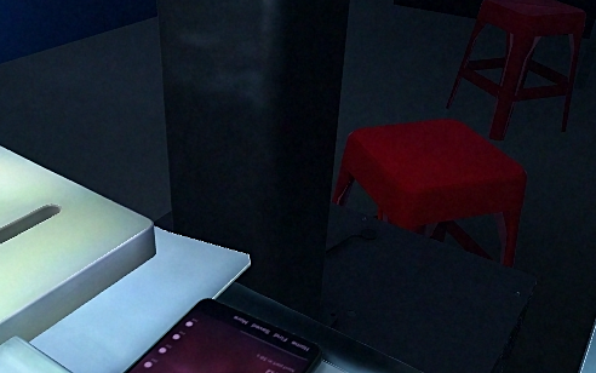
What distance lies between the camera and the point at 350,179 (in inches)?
50.25

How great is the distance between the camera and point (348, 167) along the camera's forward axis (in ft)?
4.199

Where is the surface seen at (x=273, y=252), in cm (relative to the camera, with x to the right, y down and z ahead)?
(-2.6, 6.8, 62.1)

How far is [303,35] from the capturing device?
1.762 ft

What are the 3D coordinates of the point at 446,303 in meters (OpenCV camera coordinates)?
(0.210, 0.166, 0.865)

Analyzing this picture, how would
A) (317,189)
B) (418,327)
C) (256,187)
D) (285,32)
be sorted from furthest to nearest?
(418,327)
(317,189)
(256,187)
(285,32)

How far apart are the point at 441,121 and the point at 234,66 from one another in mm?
896

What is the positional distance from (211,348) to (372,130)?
3.404 feet

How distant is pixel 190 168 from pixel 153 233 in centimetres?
44.8

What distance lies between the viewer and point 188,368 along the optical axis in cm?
28.3

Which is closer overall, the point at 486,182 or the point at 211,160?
the point at 211,160

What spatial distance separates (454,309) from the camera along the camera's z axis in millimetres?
855

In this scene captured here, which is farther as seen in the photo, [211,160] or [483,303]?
[483,303]

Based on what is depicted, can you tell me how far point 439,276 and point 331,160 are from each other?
343 mm

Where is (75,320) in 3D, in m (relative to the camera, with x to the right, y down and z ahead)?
(-0.119, 0.072, 0.316)

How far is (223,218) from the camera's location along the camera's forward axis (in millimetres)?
624

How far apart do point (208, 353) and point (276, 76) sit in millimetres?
292

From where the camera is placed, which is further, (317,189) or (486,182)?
(486,182)

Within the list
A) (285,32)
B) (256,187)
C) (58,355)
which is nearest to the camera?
(58,355)

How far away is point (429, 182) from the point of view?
3.653 feet

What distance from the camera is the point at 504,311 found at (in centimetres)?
85.7

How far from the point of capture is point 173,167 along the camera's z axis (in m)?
0.634

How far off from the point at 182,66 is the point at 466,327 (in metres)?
0.521
